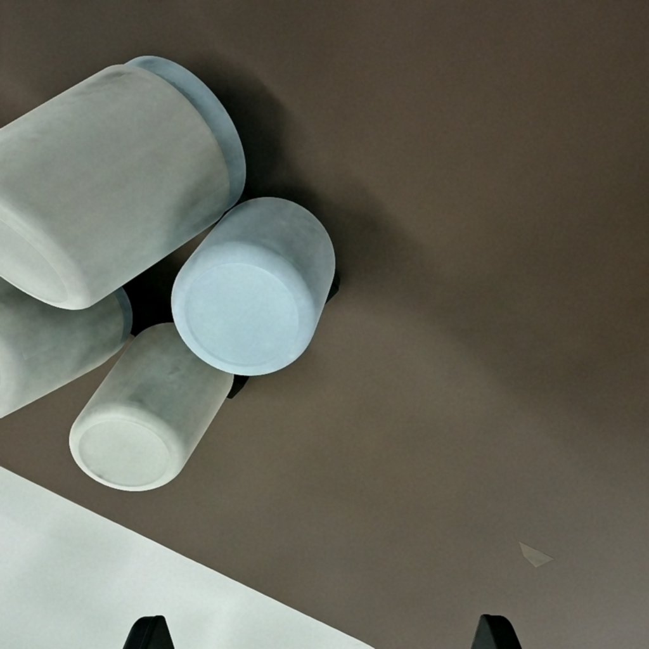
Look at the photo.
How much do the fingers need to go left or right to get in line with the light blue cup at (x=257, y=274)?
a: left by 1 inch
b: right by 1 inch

a: left by 1 inch

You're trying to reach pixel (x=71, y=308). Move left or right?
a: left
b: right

a: left

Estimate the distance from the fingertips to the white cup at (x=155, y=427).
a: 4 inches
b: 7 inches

a: 4 inches

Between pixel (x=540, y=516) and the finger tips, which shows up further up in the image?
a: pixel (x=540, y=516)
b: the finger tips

a: pixel (x=540, y=516)

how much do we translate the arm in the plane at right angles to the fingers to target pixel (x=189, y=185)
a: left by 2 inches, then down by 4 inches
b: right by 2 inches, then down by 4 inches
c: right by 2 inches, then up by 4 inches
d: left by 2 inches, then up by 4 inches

d: left by 2 inches, then up by 4 inches

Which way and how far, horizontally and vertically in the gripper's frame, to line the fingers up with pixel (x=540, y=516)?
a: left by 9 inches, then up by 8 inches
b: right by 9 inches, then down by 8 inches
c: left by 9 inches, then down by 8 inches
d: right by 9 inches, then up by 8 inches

b: right by 9 inches, then down by 8 inches

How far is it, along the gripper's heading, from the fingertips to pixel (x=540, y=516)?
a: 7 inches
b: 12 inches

a: 7 inches

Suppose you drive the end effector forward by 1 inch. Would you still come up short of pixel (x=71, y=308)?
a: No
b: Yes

b: Yes

